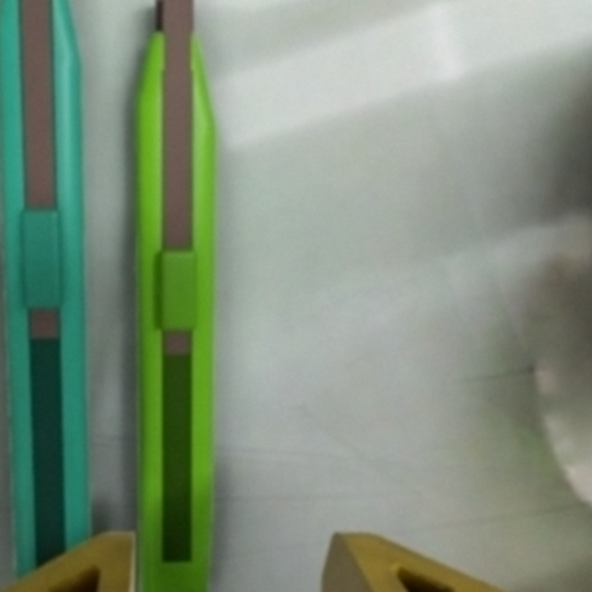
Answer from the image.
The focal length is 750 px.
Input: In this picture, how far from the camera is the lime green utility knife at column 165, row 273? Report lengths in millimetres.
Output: 119 millimeters
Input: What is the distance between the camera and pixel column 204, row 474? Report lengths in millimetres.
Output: 128 millimeters
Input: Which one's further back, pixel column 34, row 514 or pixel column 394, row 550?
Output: pixel column 34, row 514
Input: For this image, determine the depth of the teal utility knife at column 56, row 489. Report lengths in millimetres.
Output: 122 millimeters
